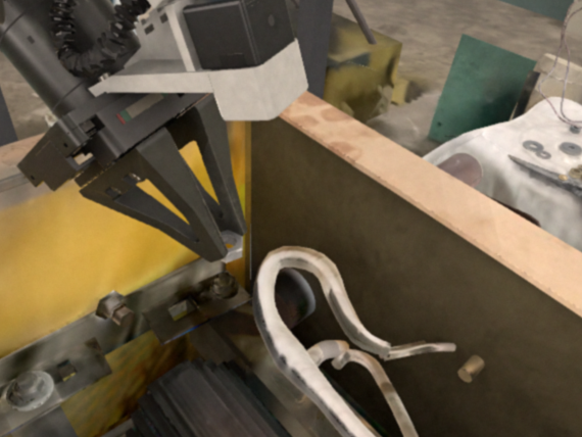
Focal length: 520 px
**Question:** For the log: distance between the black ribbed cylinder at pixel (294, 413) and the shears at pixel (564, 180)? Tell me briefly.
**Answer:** roughly 595mm

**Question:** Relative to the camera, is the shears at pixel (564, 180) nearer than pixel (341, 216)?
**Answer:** nope

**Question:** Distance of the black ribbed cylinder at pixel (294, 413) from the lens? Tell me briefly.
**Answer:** Maybe 401mm.

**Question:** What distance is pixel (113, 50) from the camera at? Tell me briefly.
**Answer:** I'd say 200mm.

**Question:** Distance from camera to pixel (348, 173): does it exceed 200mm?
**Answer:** yep

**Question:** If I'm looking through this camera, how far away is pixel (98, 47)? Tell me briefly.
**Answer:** Approximately 200mm.

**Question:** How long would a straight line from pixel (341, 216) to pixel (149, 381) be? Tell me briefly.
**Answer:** I'd say 299mm.

